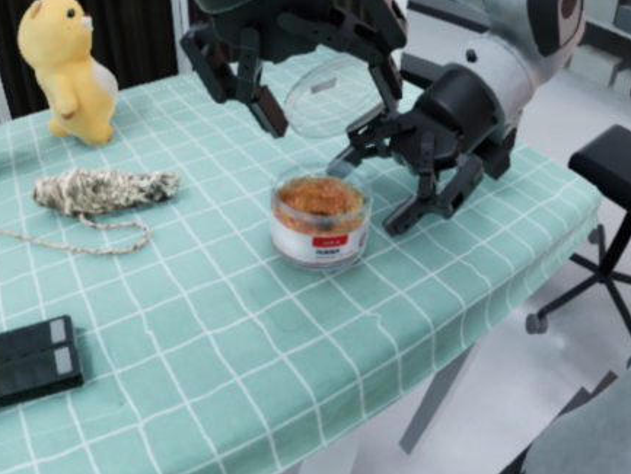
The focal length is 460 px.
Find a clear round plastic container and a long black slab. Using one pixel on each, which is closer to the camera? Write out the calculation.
Clear round plastic container: pixel (338, 203), depth ≈ 39.8 cm
Long black slab: pixel (35, 365), depth ≈ 29.6 cm
Compare the depths: 29.6 < 39.8
Closer to the camera: long black slab
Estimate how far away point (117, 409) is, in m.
0.289
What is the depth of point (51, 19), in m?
0.480
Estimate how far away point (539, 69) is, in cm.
38.5
